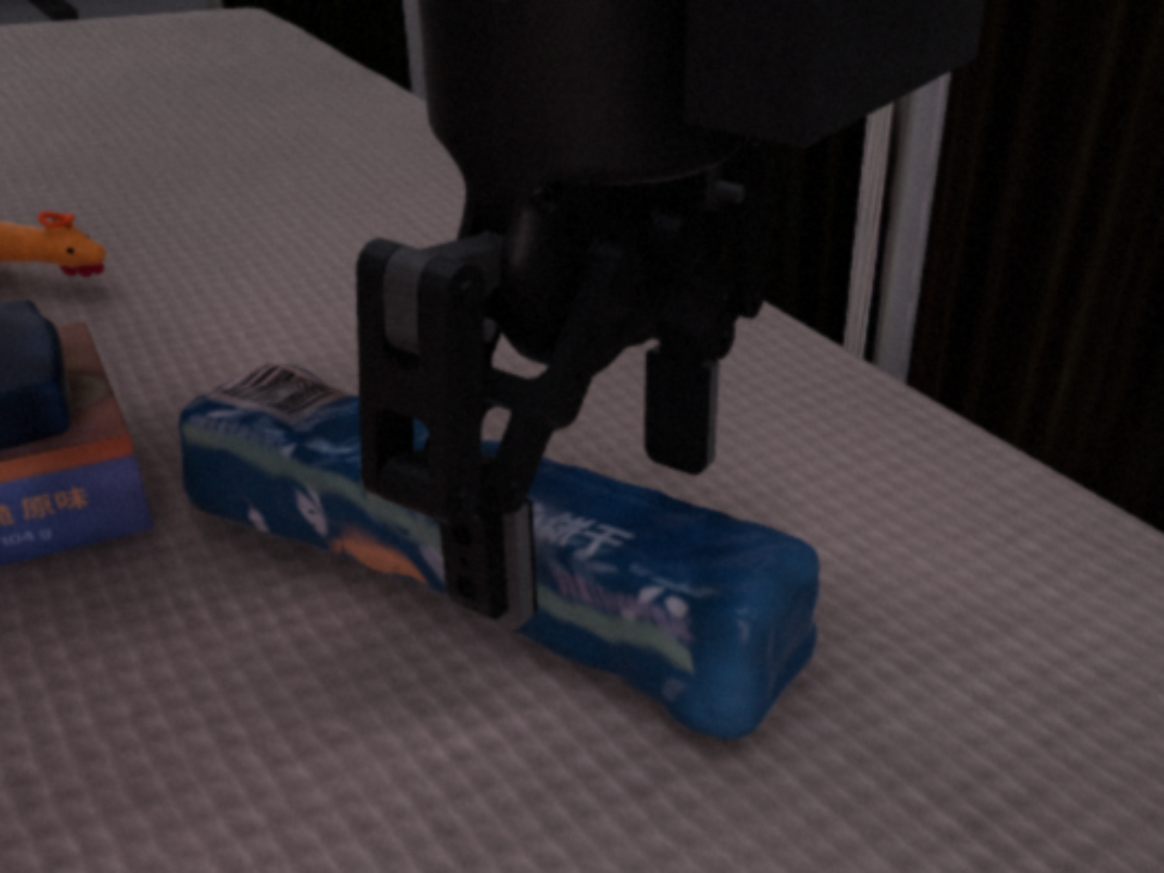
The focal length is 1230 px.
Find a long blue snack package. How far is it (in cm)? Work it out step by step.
Location: (651, 601)
Endpoints: (634, 687), (693, 505)
Size in pixels = sqrt((693 - 634)^2 + (687 - 505)^2) = 191 px
Real size ≈ 5.6 cm
Distance from the camera = focal length * real size / size in pixels = 1230 * 5.6 / 191 = 36.1 cm
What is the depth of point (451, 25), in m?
0.254
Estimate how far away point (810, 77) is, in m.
0.213
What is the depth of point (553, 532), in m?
0.350
